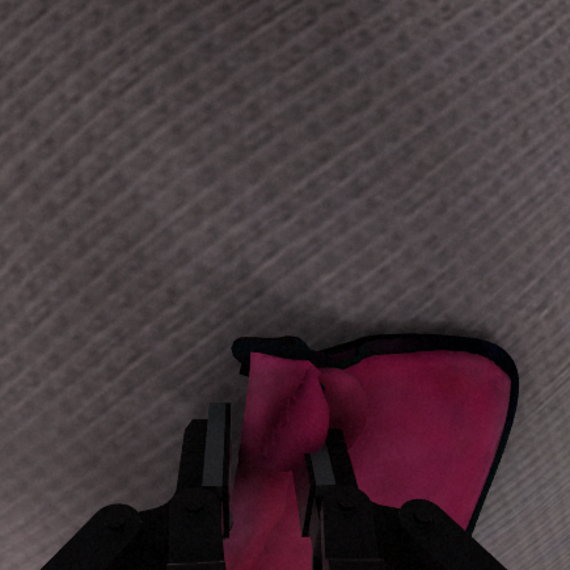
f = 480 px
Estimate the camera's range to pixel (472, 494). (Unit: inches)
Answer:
7.7in
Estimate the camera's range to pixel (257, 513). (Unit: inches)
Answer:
5.7in
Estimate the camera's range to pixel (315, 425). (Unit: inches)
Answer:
4.8in
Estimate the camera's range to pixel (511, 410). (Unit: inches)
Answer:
7.5in
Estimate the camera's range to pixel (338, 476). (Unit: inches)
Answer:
4.8in
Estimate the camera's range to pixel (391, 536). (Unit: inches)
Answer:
4.1in
